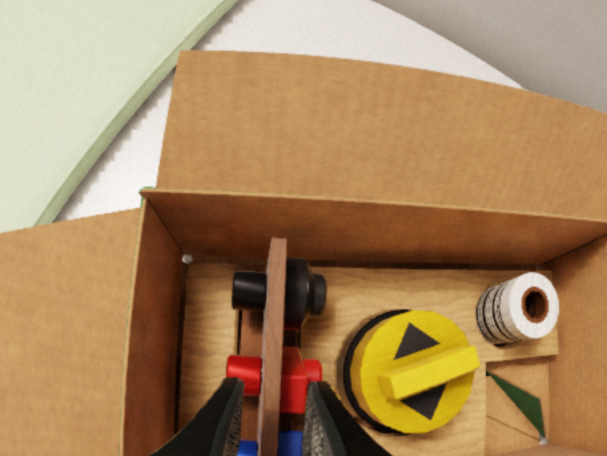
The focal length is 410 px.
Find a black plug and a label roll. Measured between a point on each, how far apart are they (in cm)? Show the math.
Black plug: pixel (249, 284), depth ~ 17.3 cm
Label roll: pixel (530, 299), depth ~ 18.5 cm
Gap across the image ~ 15.0 cm
Depth gap = 18.5 - 17.3 = 1.2 cm
Distance = sqrt(gap across the image**2 + depth gap**2) = sqrt(15.0**2 + 1.2**2) = 15.0 cm
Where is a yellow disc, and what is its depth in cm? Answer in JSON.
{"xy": [392, 368], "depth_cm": 16.2}
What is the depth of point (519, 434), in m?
0.196
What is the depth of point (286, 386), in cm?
15.0
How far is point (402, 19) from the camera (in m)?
0.300
